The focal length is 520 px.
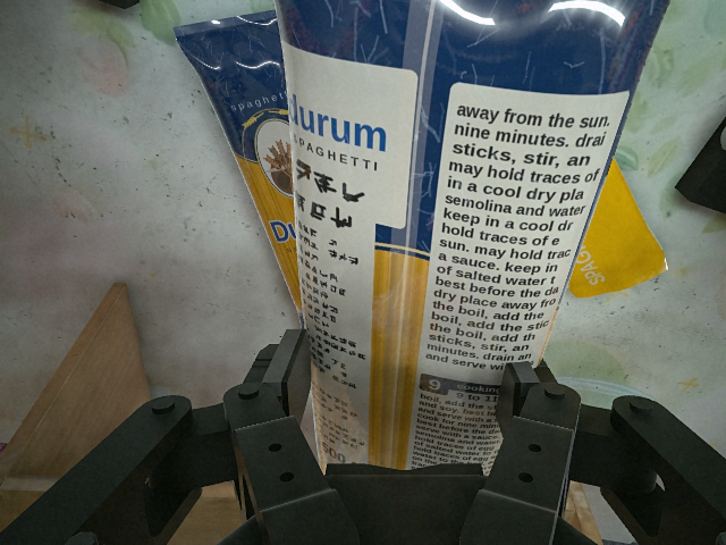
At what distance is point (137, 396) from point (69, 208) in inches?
8.28

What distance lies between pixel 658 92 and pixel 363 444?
36.4 cm

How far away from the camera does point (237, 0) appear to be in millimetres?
360

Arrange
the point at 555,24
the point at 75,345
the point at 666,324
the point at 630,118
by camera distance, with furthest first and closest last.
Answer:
the point at 666,324
the point at 75,345
the point at 630,118
the point at 555,24

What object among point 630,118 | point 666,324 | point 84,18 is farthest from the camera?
point 666,324

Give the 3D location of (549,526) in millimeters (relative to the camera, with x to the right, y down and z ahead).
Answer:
(28, 37, 75)

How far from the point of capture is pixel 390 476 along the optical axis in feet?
0.326

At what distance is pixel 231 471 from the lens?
12.6cm

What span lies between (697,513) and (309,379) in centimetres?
11.2

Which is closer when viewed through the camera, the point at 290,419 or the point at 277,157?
the point at 290,419

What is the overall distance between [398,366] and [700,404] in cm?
60.9

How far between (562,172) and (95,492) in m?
0.107

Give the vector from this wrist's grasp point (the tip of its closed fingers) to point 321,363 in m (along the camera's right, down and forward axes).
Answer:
(-0.025, 0.002, 0.001)

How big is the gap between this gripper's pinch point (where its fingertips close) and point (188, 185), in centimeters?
33.1

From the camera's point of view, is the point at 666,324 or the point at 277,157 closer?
the point at 277,157

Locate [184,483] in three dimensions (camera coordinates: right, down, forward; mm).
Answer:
(-41, 49, 123)

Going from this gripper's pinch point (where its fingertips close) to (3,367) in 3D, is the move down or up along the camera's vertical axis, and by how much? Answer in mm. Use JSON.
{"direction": "down", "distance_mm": 73}

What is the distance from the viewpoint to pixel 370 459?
190mm

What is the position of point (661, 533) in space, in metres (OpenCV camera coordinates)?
(0.060, 0.052, 0.101)

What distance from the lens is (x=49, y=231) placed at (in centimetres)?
47.1

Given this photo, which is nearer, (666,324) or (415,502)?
(415,502)

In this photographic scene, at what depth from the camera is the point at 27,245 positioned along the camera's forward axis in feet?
1.578

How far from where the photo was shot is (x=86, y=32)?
1.229 feet

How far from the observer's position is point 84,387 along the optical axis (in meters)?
0.436

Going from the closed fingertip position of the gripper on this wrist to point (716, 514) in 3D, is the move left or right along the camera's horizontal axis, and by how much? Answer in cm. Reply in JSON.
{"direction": "right", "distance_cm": 4.9}

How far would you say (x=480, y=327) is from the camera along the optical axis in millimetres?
134
